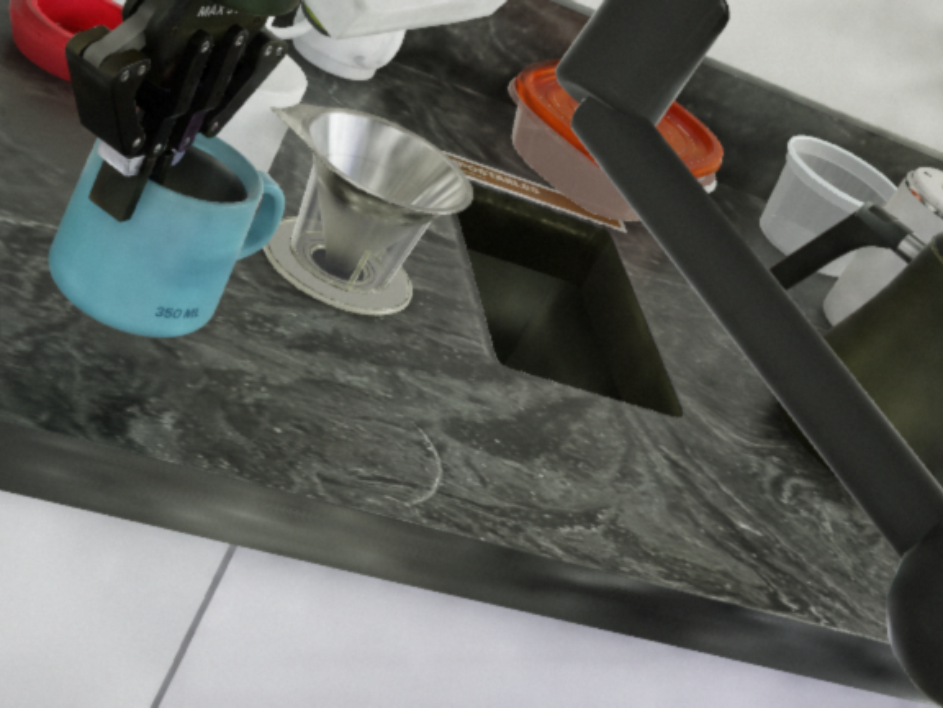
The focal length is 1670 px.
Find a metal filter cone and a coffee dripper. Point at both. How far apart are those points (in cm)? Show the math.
Metal filter cone: at (334, 171), depth: about 95.1 cm
Coffee dripper: at (334, 253), depth: about 99.1 cm
Gap across the image: about 4.5 cm
Depth gap = 99.1 - 95.1 = 4.0 cm
Distance = sqrt(gap across the image^2 + depth gap^2) = sqrt(4.5^2 + 4.0^2) = 6.0 cm
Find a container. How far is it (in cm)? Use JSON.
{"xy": [577, 184], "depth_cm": 127.9}
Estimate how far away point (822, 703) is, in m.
1.026
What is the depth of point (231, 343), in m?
0.911
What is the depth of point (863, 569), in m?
1.042
